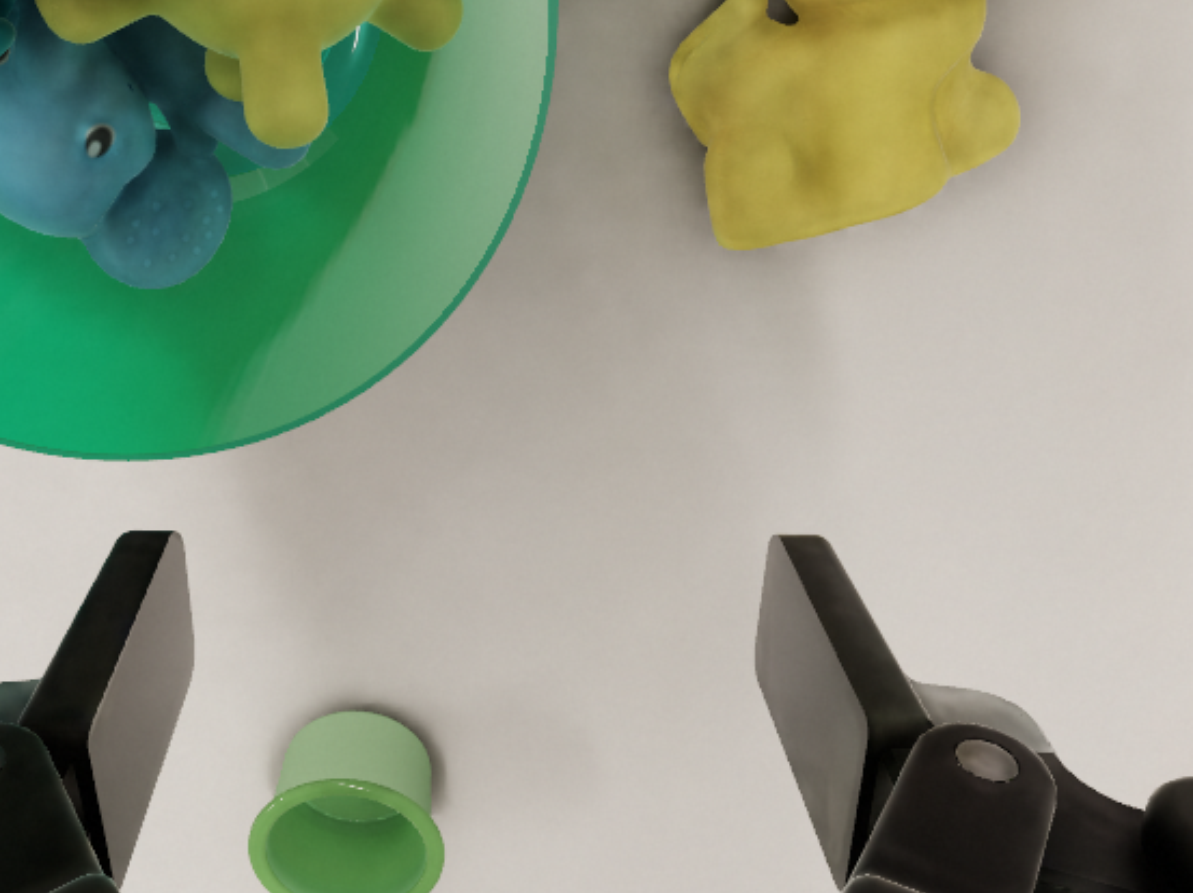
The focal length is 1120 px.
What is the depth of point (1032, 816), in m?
0.092
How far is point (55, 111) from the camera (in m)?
0.211
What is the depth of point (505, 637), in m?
0.324
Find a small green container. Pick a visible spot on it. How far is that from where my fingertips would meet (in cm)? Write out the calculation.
Where the fingertips would meet: pixel (470, 555), depth ≈ 15.2 cm
Small green container: pixel (344, 814), depth ≈ 34.8 cm
Forward = object depth - fingertip depth = 34.8 - 15.2 = 19.6 cm
Right of the fingertips ≈ -3.6 cm
Down from the fingertips ≈ 10.8 cm
Straight-line distance = sqrt(forward^2 + right^2 + down^2) = sqrt(19.6^2 + (-3.6)^2 + 10.8^2) = 22.7 cm
